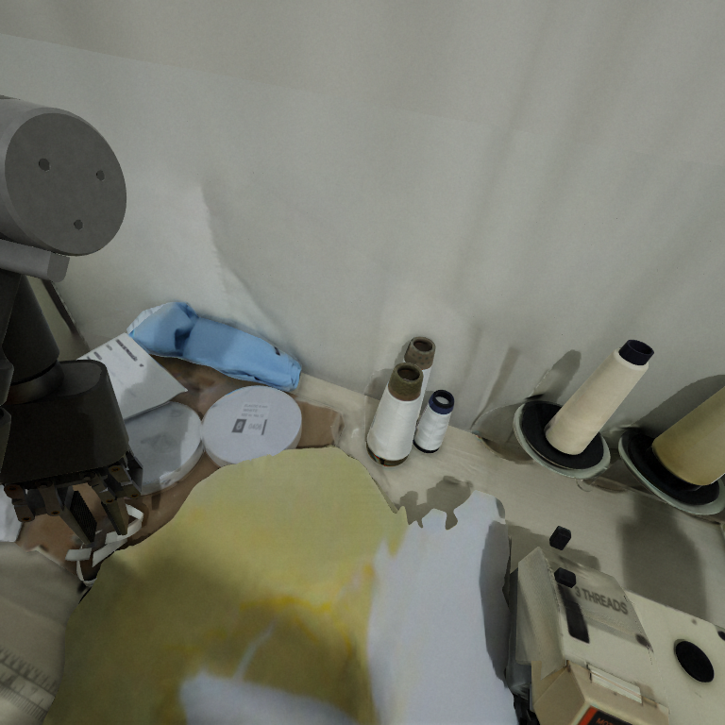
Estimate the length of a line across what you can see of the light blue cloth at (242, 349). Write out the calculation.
Physical size ≈ 36.1 cm
Edges: (135, 319), (301, 366)
Size in the image = √((301 − 135)² + (366 − 319)²) = 173 px
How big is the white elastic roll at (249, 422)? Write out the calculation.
Physical size ≈ 15.3 cm
Edges: (200, 434), (300, 411)
Size in the image = √((300 − 200)² + (434 − 411)²) = 103 px
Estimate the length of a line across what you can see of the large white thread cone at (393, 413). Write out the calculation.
Physical size ≈ 6.1 cm
Edges: (376, 410), (417, 418)
Size in the image = √((417 − 376)² + (418 − 410)²) = 42 px
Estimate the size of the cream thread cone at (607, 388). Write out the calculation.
Physical size ≈ 16.4 cm
Edges: (555, 448), (647, 344)
Size in the image = √((647 − 555)² + (448 − 344)²) = 139 px
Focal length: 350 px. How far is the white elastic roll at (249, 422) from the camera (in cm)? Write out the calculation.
Distance = focal length × physical size / size in the image = 350 × 15.3 / 103 = 52.0 cm
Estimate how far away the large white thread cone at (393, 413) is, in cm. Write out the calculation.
Distance = focal length × physical size / size in the image = 350 × 6.1 / 42 = 50.8 cm
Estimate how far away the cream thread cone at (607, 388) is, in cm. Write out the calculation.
Distance = focal length × physical size / size in the image = 350 × 16.4 / 139 = 41.3 cm
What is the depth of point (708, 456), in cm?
40.3
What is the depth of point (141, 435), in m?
0.509
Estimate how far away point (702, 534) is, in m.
0.536
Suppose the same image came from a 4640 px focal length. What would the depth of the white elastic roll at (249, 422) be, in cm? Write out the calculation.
Distance = focal length × physical size / size in the image = 4640 × 15.3 / 103 = 689.2 cm
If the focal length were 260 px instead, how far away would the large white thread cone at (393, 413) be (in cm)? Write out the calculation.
Distance = focal length × physical size / size in the image = 260 × 6.1 / 42 = 37.8 cm
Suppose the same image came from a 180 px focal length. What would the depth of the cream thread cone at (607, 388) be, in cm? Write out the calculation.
Distance = focal length × physical size / size in the image = 180 × 16.4 / 139 = 21.2 cm
